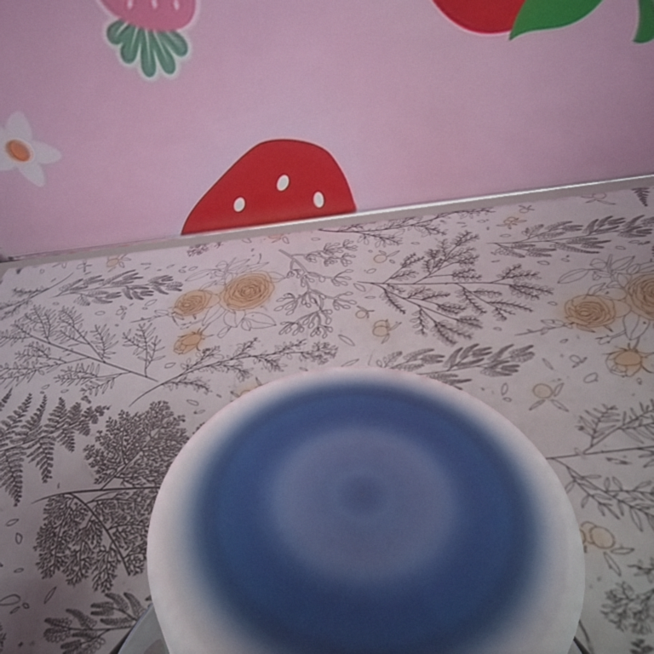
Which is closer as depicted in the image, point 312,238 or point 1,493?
point 1,493

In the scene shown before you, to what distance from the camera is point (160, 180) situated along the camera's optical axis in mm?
452

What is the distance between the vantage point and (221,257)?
42.2 centimetres

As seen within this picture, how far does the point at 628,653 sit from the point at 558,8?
357 mm

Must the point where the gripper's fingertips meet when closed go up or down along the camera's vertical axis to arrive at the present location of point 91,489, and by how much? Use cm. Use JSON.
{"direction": "down", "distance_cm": 3.6}

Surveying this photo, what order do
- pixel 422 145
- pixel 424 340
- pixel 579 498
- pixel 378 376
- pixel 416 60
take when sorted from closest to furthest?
pixel 378 376 < pixel 579 498 < pixel 424 340 < pixel 416 60 < pixel 422 145

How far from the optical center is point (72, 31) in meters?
0.372

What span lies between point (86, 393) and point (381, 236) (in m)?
0.230

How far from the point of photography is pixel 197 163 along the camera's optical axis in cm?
43.9

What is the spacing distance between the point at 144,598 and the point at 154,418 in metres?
0.103

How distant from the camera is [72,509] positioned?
11.40 inches

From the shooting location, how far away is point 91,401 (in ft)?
1.123

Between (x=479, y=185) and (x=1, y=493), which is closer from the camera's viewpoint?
(x=1, y=493)

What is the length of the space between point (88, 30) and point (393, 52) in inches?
8.25

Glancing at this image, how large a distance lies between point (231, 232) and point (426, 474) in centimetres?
44.8

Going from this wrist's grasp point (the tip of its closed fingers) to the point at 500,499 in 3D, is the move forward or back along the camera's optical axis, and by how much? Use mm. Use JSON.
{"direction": "back", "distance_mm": 55}

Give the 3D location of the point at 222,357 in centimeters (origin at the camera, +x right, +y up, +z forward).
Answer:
(-6.7, -1.9, 34.6)

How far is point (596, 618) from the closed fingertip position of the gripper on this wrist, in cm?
16.3

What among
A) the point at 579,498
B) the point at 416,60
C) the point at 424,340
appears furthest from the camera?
the point at 416,60

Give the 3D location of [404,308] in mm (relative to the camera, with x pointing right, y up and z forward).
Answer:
(49, 12, 343)

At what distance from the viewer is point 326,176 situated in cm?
44.1

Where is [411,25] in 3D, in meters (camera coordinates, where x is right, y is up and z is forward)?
(0.056, 0.199, 0.357)

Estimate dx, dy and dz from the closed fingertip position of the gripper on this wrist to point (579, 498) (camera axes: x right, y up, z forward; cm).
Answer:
(10.8, -2.3, 14.8)

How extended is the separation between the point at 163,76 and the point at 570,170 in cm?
31.6

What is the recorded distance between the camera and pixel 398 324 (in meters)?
0.335

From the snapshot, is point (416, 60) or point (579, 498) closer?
point (579, 498)

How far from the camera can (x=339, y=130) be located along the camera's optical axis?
0.412 m
